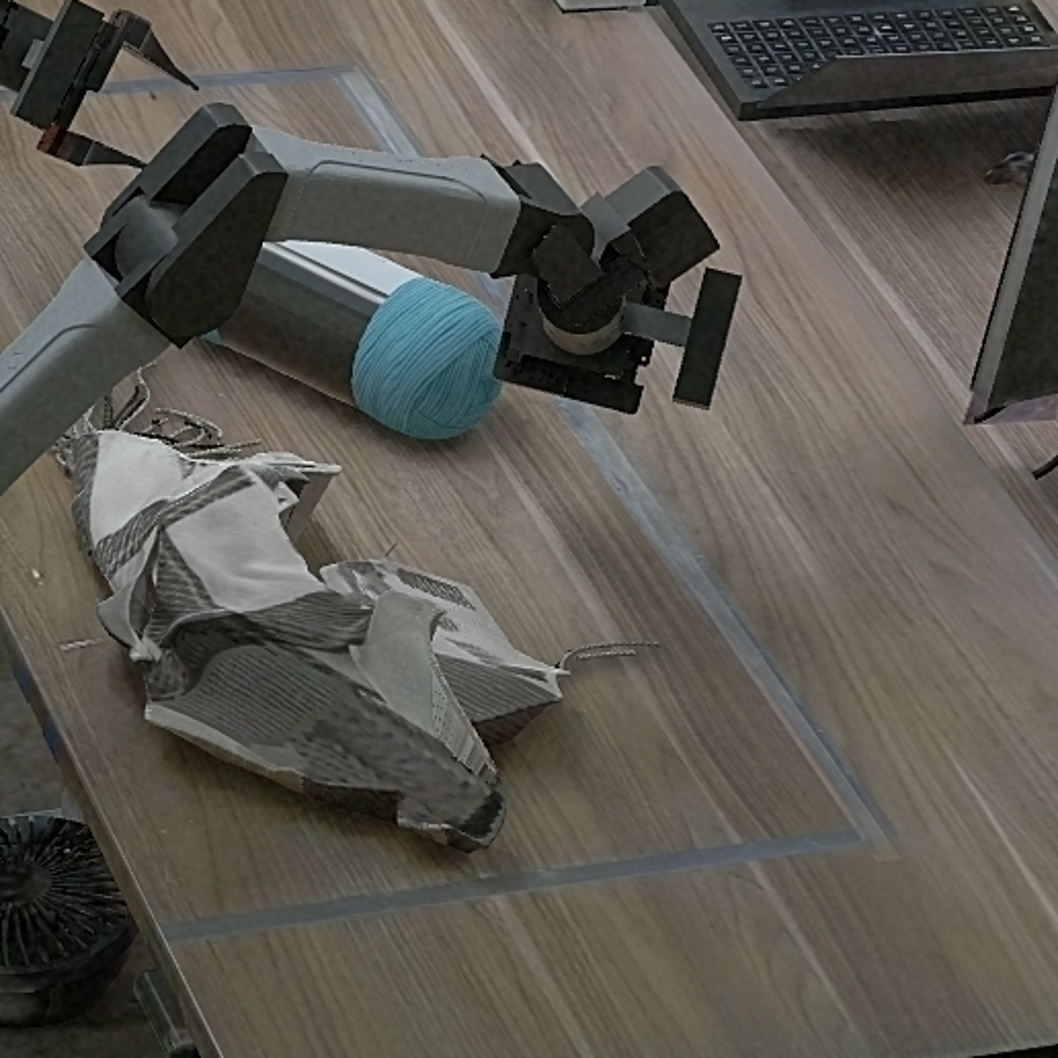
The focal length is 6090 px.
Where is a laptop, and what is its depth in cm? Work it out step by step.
Location: (819, 15)
Opposite edges: (689, 45), (1053, 29)
Size in the image = √((1053 − 689)² + (45 − 29)²) = 364 px
True size ≈ 31.3 cm
Depth = focal length × true size / size in the image = 6090 × 31.3 / 364 = 523.7 cm
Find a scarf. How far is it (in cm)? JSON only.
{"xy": [386, 669], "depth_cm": 386.2}
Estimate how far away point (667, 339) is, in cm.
403.4
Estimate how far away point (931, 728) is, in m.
4.022
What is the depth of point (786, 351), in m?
4.417
